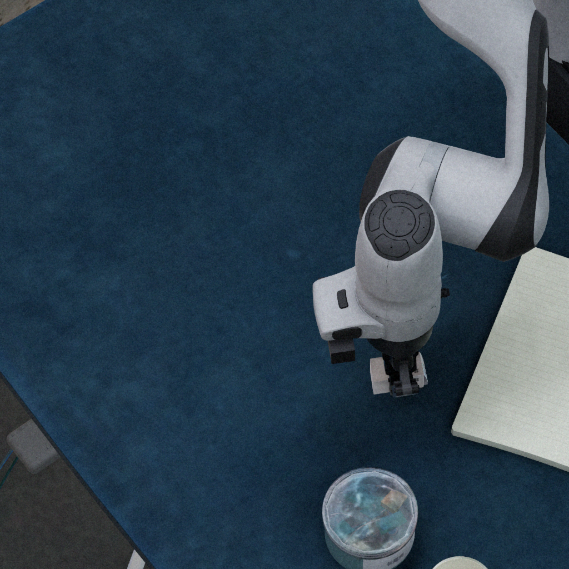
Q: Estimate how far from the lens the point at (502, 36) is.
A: approx. 7.2 feet
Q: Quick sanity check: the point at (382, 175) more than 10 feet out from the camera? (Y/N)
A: N
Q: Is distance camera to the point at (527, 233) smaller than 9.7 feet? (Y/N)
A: Y
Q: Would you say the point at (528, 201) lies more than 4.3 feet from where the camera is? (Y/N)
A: Y
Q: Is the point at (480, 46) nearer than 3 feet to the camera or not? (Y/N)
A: N
